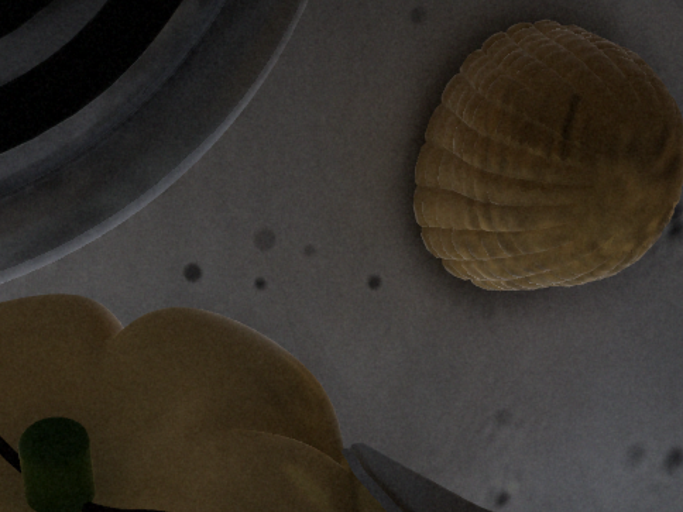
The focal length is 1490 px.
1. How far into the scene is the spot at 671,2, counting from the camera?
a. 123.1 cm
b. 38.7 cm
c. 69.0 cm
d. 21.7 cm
d.
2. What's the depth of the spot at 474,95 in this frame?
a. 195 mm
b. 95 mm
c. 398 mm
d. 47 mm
a.
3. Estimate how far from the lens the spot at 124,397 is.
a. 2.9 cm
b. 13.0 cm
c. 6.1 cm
b.
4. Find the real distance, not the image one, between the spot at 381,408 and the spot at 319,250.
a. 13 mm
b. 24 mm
b.
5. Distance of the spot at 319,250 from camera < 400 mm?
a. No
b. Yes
b.
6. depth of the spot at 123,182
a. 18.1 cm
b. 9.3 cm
a.
